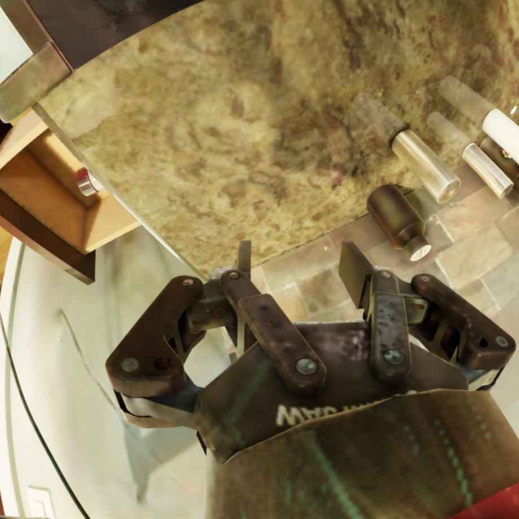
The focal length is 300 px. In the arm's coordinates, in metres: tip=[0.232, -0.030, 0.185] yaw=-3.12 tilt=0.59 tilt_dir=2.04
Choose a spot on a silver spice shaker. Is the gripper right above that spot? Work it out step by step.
Silver spice shaker: pixel (498, 183)
Where the gripper would land: (245, 148)
Error right in the picture ~ 0.299 m
Error up in the picture ~ -0.032 m
Picture right, in the arm's axes = (cos(yaw), sin(yaw)) = (cos(-3.12), sin(-3.12)) = (-1.000, -0.022)
Picture up, in the arm's axes = (-sin(yaw), cos(yaw)) = (0.022, -1.000)
Move = error right * picture right + error up * picture up = 0.299 * (-1.000, -0.022) + (-0.032) * (0.022, -1.000) = (-0.300, 0.025) m
Target = tip + move = (0.232, -0.030) + (-0.300, 0.025) = (-0.068, -0.005) m
Length of the move = sqrt((-0.300)**2 + 0.025**2) = 0.301 m
Lined up (within 0.02 m)? 0.301 >= 0.02, so no
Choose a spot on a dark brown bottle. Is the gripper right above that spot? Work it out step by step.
Dark brown bottle: pixel (394, 220)
Where the gripper would land: (245, 148)
Error right in the picture ~ 0.154 m
Error up in the picture ~ -0.083 m
Picture right, in the arm's axes = (cos(yaw), sin(yaw)) = (cos(-3.12), sin(-3.12)) = (-1.000, -0.022)
Picture up, in the arm's axes = (-sin(yaw), cos(yaw)) = (0.022, -1.000)
Move = error right * picture right + error up * picture up = 0.154 * (-1.000, -0.022) + (-0.083) * (0.022, -1.000) = (-0.156, 0.080) m
Target = tip + move = (0.232, -0.030) + (-0.156, 0.080) = (0.076, 0.050) m
Length of the move = sqrt((-0.156)**2 + 0.080**2) = 0.175 m
Lined up (within 0.02 m)? 0.175 >= 0.02, so no
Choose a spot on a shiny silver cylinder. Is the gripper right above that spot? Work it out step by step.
Shiny silver cylinder: pixel (404, 147)
Where the gripper would land: (245, 148)
Error right in the picture ~ 0.154 m
Error up in the picture ~ -0.005 m
Picture right, in the arm's axes = (cos(yaw), sin(yaw)) = (cos(-3.12), sin(-3.12)) = (-1.000, -0.022)
Picture up, in the arm's axes = (-sin(yaw), cos(yaw)) = (0.022, -1.000)
Move = error right * picture right + error up * picture up = 0.154 * (-1.000, -0.022) + (-0.005) * (0.022, -1.000) = (-0.154, 0.002) m
Target = tip + move = (0.232, -0.030) + (-0.154, 0.002) = (0.078, -0.028) m
Length of the move = sqrt((-0.154)**2 + 0.002**2) = 0.154 m
Lined up (within 0.02 m)? 0.154 >= 0.02, so no
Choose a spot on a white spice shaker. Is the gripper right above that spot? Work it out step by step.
White spice shaker: pixel (511, 139)
Where the gripper would land: (245, 148)
Error right in the picture ~ 0.314 m
Error up in the picture ~ 0.020 m
Picture right, in the arm's axes = (cos(yaw), sin(yaw)) = (cos(-3.12), sin(-3.12)) = (-1.000, -0.022)
Picture up, in the arm's axes = (-sin(yaw), cos(yaw)) = (0.022, -1.000)
Move = error right * picture right + error up * picture up = 0.314 * (-1.000, -0.022) + 0.020 * (0.022, -1.000) = (-0.314, -0.027) m
Target = tip + move = (0.232, -0.030) + (-0.314, -0.027) = (-0.082, -0.057) m
Length of the move = sqrt((-0.314)**2 + (-0.027)**2) = 0.315 m
Lined up (within 0.02 m)? 0.315 >= 0.02, so no
